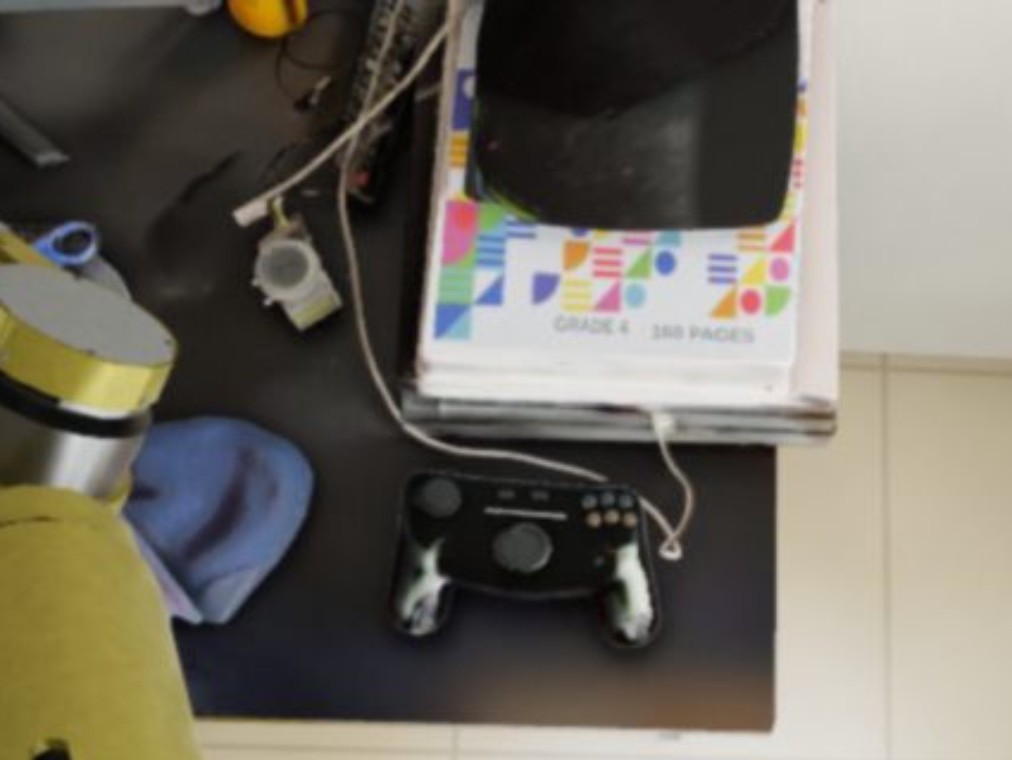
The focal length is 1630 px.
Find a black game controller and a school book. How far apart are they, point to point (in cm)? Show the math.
Black game controller: at (508, 539), depth ≈ 96.2 cm
School book: at (775, 384), depth ≈ 96.6 cm
Difference in the image plane ≈ 18.2 cm
Depth difference = 96.6 − 96.2 = 0.4 cm
Total distance = √(difference in the image plane² + depth difference²) = √(18.2² + 0.4²) = 18.2 cm
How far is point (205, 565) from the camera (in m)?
0.964
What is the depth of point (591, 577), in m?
0.966
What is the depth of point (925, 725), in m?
1.763
